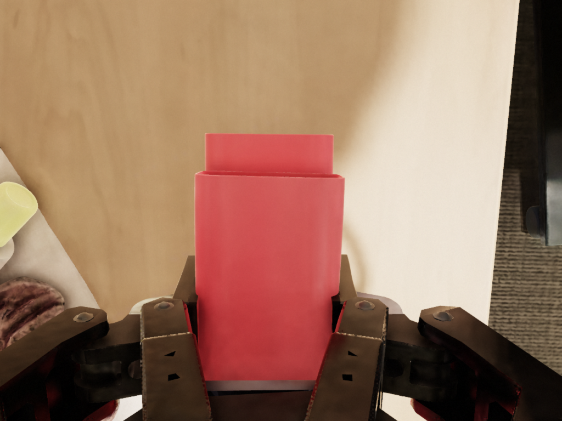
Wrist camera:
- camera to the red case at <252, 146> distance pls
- 17.3 cm
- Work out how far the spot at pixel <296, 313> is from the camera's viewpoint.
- 15.8 cm
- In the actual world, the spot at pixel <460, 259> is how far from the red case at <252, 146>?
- 17.4 cm
